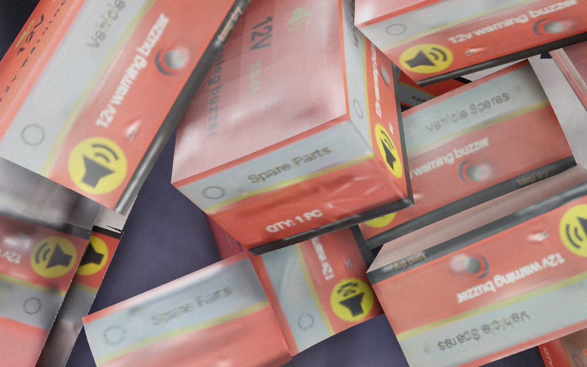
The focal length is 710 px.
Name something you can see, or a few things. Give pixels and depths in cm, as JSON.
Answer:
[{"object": "packed box", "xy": [502, 147], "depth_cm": 25.0}]

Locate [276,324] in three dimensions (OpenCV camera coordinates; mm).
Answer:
(-5, 44, 218)

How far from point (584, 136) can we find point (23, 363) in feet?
0.795

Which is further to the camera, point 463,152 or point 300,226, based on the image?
point 463,152

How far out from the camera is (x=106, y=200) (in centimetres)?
20.2

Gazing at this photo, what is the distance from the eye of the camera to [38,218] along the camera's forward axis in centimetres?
25.3

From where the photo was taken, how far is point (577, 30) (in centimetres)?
20.0

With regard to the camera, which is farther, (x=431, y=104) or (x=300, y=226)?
(x=431, y=104)

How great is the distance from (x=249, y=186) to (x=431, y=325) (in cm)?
8.3

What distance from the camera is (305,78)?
190mm

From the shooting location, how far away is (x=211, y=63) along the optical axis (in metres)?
0.208

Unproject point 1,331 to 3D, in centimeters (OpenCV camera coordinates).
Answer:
(-9.6, 4.9, 23.3)

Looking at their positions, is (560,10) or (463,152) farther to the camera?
(463,152)

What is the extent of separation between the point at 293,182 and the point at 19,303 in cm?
10.9

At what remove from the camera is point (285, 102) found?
0.620 feet

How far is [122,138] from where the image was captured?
20.0 centimetres

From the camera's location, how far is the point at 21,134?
0.614ft

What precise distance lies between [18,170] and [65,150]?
0.259 ft
